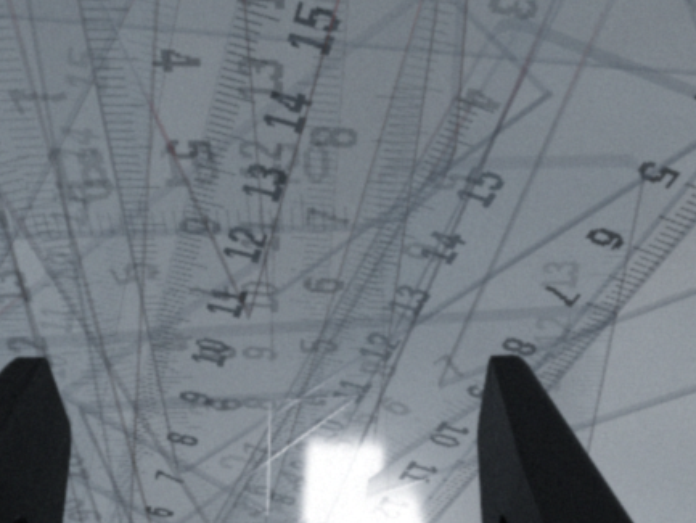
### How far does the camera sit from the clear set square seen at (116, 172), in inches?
The clear set square seen at (116, 172) sits about 3.3 inches away.

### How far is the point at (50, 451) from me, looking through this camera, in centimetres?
9.6 centimetres.

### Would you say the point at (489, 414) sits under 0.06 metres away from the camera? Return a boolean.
false

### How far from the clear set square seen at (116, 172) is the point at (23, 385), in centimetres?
2.2 centimetres or so.

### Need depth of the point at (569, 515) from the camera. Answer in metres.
Somewhere near 0.072 metres.

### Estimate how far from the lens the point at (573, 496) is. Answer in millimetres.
Depth: 74 millimetres.

